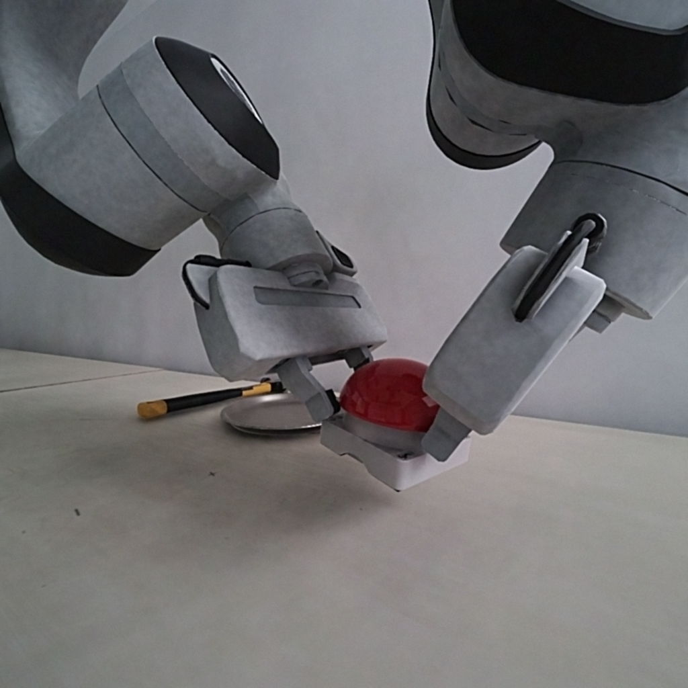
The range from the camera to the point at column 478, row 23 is 14.3 cm.
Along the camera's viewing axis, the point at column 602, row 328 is 18.3 cm out.
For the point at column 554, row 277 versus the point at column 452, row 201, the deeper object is the point at column 452, row 201.
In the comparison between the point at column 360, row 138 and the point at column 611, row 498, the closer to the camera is the point at column 611, row 498.
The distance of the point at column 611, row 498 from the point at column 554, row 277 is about 29.0 cm.
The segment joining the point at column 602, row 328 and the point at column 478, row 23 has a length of 15.3 cm.
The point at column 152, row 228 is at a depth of 24.4 cm.
